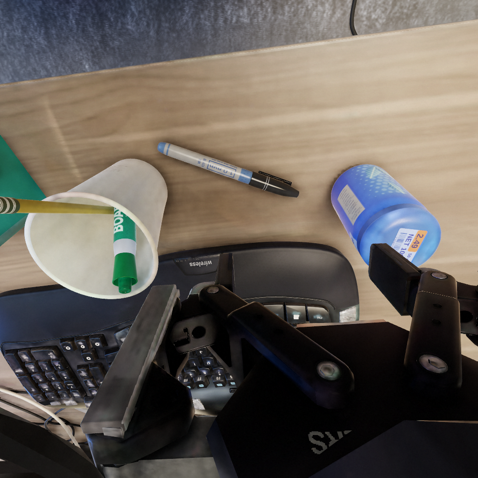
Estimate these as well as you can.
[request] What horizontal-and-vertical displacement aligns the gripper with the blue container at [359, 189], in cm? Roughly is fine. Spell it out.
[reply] right by six centimetres, up by two centimetres
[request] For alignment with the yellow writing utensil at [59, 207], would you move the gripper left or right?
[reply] left
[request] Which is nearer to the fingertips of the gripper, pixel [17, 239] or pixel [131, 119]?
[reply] pixel [131, 119]
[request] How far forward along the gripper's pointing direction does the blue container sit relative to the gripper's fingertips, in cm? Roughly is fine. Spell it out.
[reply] eight centimetres
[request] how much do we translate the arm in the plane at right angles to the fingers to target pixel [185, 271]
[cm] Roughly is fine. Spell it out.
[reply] left by nine centimetres, down by eight centimetres
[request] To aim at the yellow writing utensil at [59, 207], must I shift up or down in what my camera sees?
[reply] up
